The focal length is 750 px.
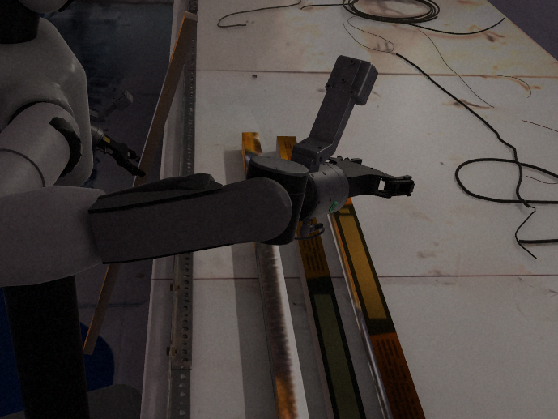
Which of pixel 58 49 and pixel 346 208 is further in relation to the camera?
pixel 346 208

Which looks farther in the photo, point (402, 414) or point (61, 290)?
point (61, 290)

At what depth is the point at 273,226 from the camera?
68.4 centimetres

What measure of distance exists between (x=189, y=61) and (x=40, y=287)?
50.14 inches

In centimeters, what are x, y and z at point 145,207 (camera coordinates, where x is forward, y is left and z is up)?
(68.2, 12.2, 0.2)

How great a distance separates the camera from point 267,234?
68.6 centimetres

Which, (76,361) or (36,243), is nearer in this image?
(36,243)

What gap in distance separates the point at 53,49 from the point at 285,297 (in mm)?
574

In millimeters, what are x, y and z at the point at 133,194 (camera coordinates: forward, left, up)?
(723, 141, 14)

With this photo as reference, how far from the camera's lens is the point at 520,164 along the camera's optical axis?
76.26 inches

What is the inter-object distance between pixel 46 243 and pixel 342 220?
37.08 inches

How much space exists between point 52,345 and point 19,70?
566mm

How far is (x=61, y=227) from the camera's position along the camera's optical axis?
2.326 feet

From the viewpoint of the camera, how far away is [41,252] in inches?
28.04

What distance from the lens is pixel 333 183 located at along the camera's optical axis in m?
0.79

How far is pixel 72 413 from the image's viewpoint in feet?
4.98

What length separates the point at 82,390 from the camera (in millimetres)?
1522
